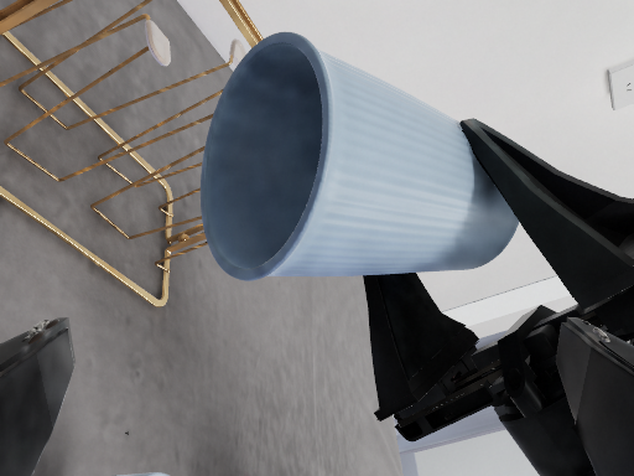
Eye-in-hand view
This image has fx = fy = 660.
Operator: how far away is the point at (x=154, y=356) from the camera in this shot
No need to be exact.
Robot: 50 centimeters.
Operator: What is the range offset of the gold cup holder @ (x=11, y=13) behind the point at (x=56, y=373)? No need to be exact.
Robot: 27 centimeters.
Operator: between the point at (x=192, y=260) and the point at (x=445, y=122) which is further from camera
Robot: The point at (x=192, y=260).
Operator: Please verify whether the lens is less than 63 centimeters from the point at (x=464, y=258). Reply YES or NO.
Robot: YES.
Operator: Ranking the point at (x=203, y=368) and the point at (x=472, y=108) by distance from the camera, which comes out farther?
Robot: The point at (x=472, y=108).
